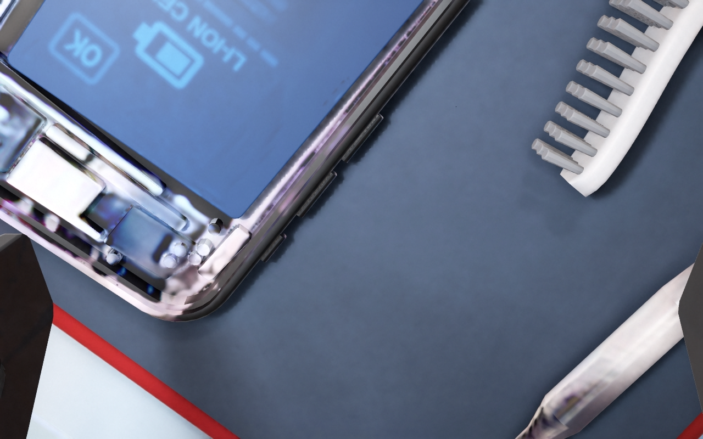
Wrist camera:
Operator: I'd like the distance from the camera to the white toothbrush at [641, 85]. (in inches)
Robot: 4.5 in
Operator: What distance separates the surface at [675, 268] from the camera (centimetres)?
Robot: 13.7 cm
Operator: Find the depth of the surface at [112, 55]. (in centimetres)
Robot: 11.8 cm
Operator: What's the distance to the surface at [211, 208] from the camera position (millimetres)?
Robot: 131 mm
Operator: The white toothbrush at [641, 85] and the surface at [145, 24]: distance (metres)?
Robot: 0.080 m
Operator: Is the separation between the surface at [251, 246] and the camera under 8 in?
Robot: yes
